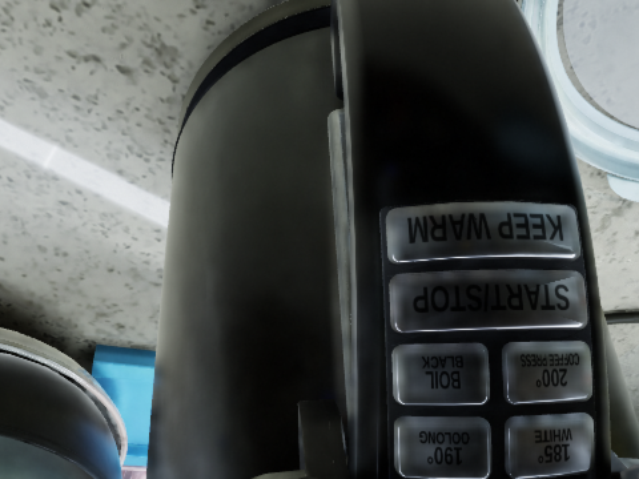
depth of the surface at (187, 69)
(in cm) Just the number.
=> 32.4
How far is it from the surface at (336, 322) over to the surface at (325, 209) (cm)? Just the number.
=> 3.8
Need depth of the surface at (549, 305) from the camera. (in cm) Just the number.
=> 11.2
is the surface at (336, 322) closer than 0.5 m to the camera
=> Yep.
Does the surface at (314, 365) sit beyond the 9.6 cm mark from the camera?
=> Yep.
